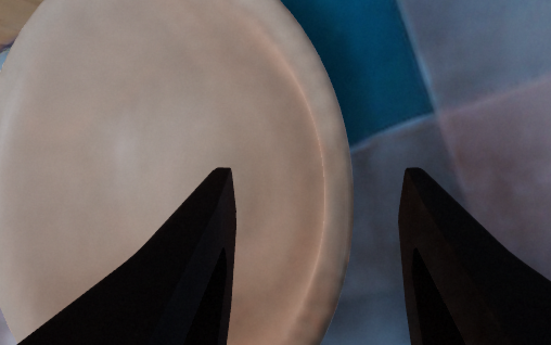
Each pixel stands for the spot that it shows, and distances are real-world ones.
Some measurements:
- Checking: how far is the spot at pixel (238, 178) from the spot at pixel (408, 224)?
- From the spot at pixel (238, 178) to the spot at pixel (408, 224) it is 72 mm.
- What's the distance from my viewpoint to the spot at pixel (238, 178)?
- The spot at pixel (238, 178) sits 162 mm from the camera.
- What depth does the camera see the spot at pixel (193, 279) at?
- Relative to the camera, the spot at pixel (193, 279) sits at a depth of 74 mm.
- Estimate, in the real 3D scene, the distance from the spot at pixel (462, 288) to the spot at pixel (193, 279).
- distance from the spot at pixel (462, 288) to the spot at pixel (193, 279) is roughly 34 mm
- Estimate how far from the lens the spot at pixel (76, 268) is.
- In camera coordinates, the spot at pixel (76, 268) has a depth of 167 mm.
